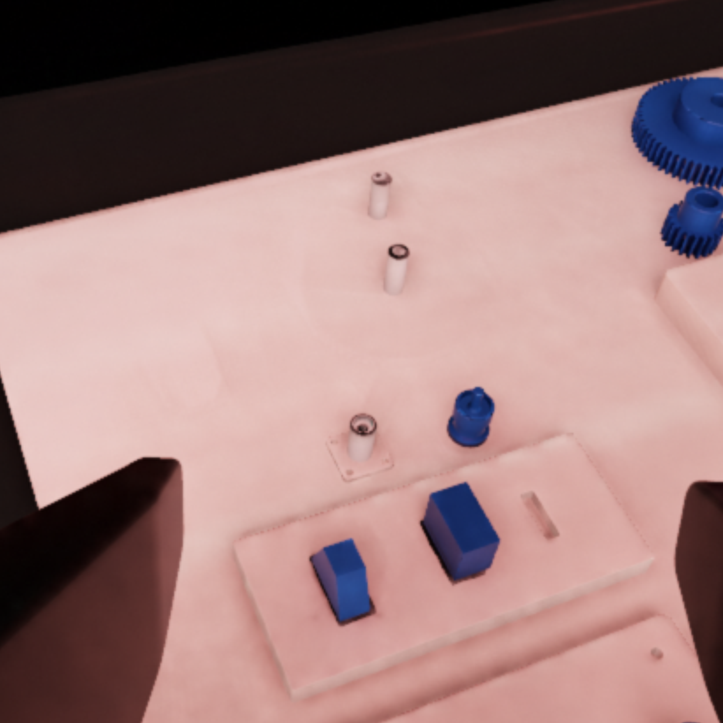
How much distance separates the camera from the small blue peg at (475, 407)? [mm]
334 millimetres

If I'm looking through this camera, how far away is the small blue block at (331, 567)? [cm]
28.2 centimetres

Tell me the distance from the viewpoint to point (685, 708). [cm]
28.2 centimetres

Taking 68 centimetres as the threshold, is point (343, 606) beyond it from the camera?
No

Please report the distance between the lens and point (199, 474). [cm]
32.7 centimetres

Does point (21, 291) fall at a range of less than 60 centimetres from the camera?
Yes

